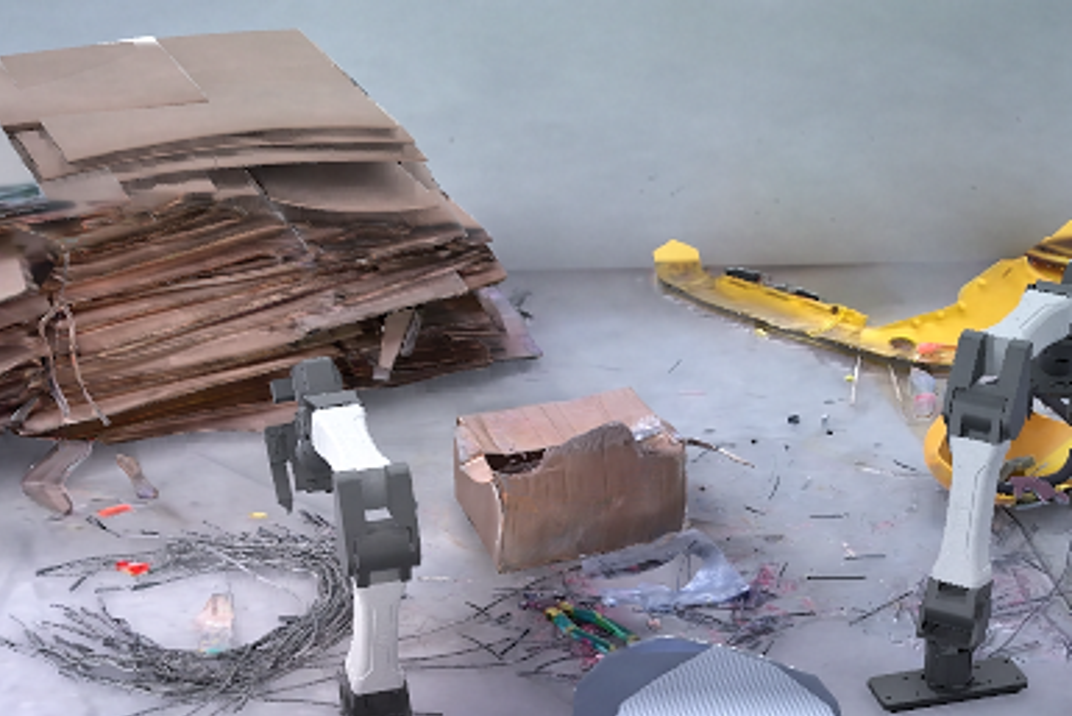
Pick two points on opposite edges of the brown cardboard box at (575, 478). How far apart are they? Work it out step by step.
Physical span ≈ 41.1 cm
Edge pixels: (457, 499), (729, 452)
Span in pixels = √((729 - 457)² + (499 - 452)²) = 276 px
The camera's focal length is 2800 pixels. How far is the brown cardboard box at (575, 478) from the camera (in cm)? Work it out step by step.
Distance = focal length × physical span / span in pixels = 2800 × 41.1 / 276 = 417.0 cm
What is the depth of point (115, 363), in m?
4.345
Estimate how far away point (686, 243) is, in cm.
504.3
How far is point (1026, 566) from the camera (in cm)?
395.4
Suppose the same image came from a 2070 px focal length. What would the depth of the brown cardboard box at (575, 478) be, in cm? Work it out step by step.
Distance = focal length × physical span / span in pixels = 2070 × 41.1 / 276 = 308.2 cm
